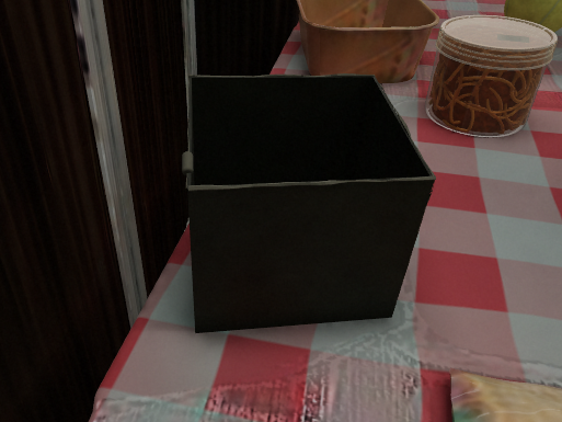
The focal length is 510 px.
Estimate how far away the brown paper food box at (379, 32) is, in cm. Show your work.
Real size ≈ 12.4 cm
Edges: (300, 32), (431, 32)
Size in pixels = 431 - 300 = 131 px
Depth = focal length · real size / size in pixels = 510 · 12.4 / 131 = 48.3 cm
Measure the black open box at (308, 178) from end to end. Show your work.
Real size ≈ 13.4 cm
Edges: (300, 74), (320, 323)
Size in pixels = √((320 - 300)² + (323 - 74)²) = 250 px
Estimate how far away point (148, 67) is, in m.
0.842
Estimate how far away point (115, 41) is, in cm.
67.8
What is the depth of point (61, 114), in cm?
56.3
